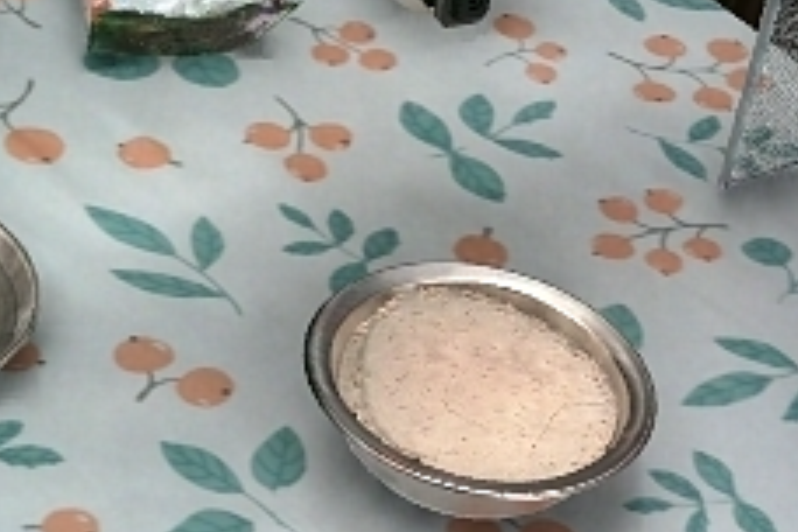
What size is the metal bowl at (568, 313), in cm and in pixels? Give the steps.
Real span ~ 13.4 cm
Opposite edges: (312, 390), (654, 390)
Apparent span = 654 - 312 = 342 px
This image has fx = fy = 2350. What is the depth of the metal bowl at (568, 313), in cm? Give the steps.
Depth = focal length * real span / apparent span = 2350 * 13.4 / 342 = 92.1 cm
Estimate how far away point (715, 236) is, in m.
1.050
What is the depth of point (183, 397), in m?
0.909
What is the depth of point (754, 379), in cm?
97.9
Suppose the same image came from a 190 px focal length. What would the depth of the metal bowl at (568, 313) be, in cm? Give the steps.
Depth = focal length * real span / apparent span = 190 * 13.4 / 342 = 7.4 cm
